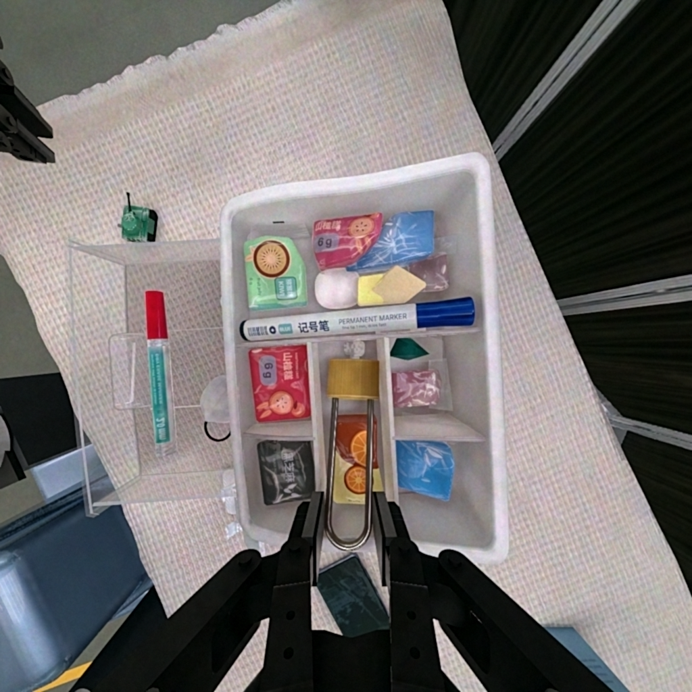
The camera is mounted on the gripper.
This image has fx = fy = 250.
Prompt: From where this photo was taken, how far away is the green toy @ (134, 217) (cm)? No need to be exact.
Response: approximately 34 cm

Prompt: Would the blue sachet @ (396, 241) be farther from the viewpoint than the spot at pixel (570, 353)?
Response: no

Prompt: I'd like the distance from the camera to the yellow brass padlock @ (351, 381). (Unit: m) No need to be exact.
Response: approximately 0.16 m

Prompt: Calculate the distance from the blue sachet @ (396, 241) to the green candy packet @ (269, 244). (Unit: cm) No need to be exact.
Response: approximately 8 cm

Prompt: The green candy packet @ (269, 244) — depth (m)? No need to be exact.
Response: approximately 0.16 m

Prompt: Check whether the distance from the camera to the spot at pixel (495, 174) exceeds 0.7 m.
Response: no

